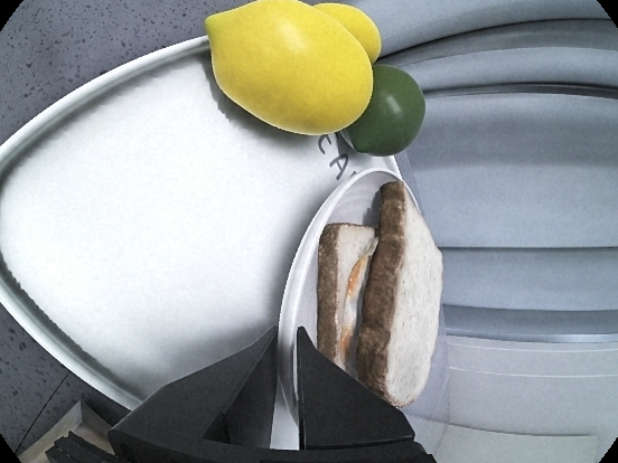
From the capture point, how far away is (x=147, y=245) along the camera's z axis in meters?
0.085

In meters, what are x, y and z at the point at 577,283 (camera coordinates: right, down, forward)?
(0.463, 0.089, 0.257)

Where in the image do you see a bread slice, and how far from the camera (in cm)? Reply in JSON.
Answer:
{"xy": [403, 306], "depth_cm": 12.9}

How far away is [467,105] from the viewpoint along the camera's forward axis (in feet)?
0.754

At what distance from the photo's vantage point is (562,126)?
0.176m

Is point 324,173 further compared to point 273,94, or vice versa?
point 324,173

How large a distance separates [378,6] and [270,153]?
25.8 centimetres

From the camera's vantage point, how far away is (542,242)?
0.256 meters

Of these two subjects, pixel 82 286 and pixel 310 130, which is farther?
pixel 310 130

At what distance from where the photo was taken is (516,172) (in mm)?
268

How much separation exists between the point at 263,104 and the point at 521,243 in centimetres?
38.3

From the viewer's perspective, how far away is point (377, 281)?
13.1cm

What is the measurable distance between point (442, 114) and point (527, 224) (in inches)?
7.75

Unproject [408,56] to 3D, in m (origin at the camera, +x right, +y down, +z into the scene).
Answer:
(0.140, -0.248, 0.282)

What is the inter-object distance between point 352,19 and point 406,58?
243 millimetres

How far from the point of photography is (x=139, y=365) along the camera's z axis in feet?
0.251

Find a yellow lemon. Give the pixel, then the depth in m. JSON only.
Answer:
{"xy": [312, 93], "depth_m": 0.089}

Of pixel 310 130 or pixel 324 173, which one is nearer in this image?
pixel 310 130

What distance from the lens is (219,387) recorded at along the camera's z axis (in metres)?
0.052
